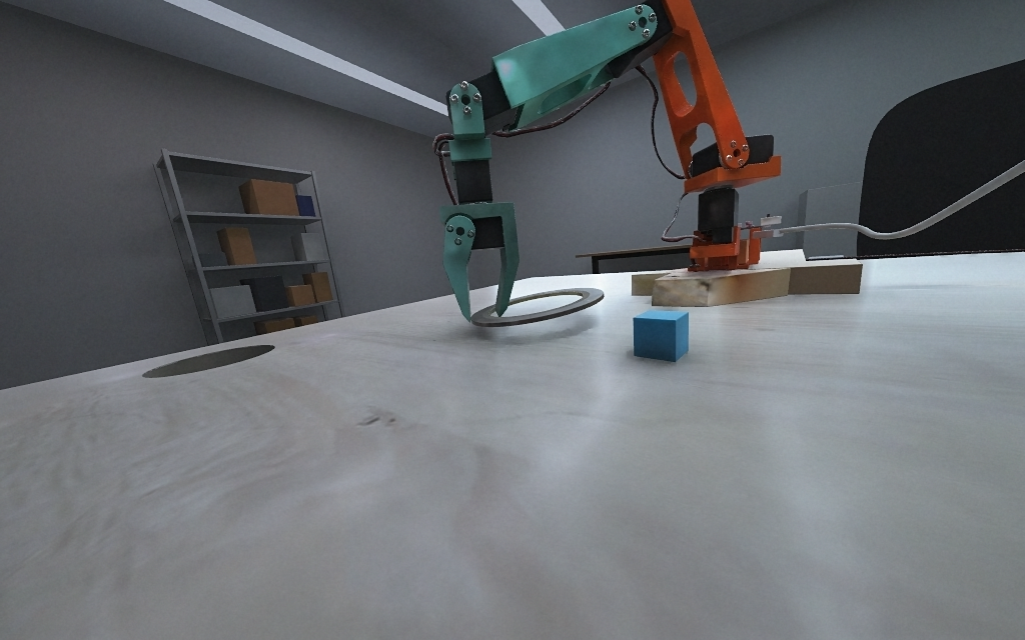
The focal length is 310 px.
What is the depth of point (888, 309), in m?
0.19
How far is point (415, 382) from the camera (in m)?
0.15
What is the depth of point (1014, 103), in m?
0.74
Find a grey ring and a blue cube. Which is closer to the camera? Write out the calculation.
Grey ring: at (487, 320), depth ≈ 21.8 cm
Blue cube: at (671, 338), depth ≈ 14.0 cm
Comparison: 14.0 < 21.8
Closer to the camera: blue cube
